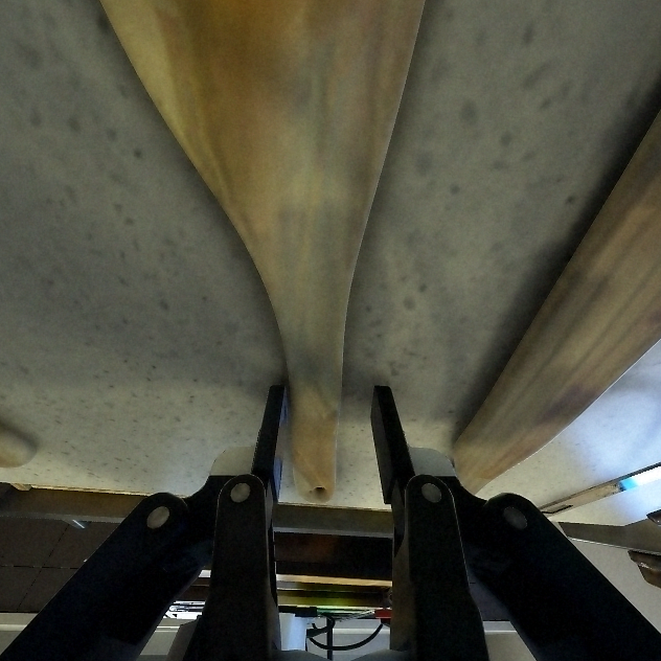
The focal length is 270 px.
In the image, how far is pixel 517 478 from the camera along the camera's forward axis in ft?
0.55

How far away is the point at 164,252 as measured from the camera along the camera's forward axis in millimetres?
76

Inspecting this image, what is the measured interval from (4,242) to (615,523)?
16.46 inches

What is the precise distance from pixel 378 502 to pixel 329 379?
15.0 centimetres

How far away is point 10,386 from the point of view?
0.11 metres

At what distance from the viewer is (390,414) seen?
9.2 centimetres

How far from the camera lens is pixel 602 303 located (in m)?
0.08

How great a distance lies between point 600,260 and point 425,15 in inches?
2.55

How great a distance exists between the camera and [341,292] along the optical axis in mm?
77

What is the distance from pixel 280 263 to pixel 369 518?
470 mm

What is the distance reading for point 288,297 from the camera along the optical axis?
7.7cm

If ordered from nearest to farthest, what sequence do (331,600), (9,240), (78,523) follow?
1. (9,240)
2. (331,600)
3. (78,523)

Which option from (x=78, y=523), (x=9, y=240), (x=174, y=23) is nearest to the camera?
(x=174, y=23)

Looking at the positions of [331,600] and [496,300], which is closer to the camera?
[496,300]

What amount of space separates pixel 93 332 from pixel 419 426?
0.14 m

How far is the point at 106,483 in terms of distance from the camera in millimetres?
165

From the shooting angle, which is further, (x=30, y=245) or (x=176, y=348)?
(x=176, y=348)

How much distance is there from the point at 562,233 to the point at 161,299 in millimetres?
116

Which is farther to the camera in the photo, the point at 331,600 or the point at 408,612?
the point at 331,600

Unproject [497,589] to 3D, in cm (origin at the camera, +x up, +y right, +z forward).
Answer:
(-6.9, 4.4, 6.7)

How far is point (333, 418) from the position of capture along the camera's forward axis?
0.373 feet

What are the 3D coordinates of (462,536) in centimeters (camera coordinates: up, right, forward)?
(-5.2, 3.3, 6.3)

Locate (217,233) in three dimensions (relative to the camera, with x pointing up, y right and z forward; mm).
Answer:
(25, -30, 73)
